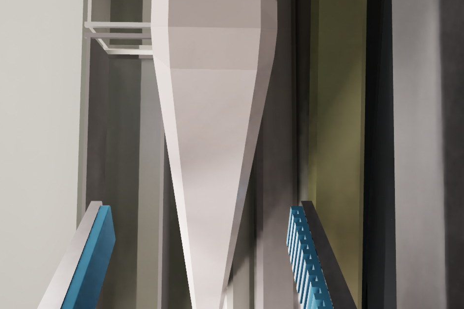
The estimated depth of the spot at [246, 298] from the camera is 28.6 centimeters.
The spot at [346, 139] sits 14.1 centimeters from the gripper's fingertips.
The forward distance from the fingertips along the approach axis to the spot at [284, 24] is 19.0 centimeters.
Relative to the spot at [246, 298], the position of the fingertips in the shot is higher.
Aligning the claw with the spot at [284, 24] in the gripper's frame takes 5.5 centimeters right and 2.3 centimeters up.
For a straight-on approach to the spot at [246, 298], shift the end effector 2.7 centimeters right and 14.0 centimeters down.
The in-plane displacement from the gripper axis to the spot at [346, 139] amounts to 8.5 centimeters right and 2.7 centimeters down.
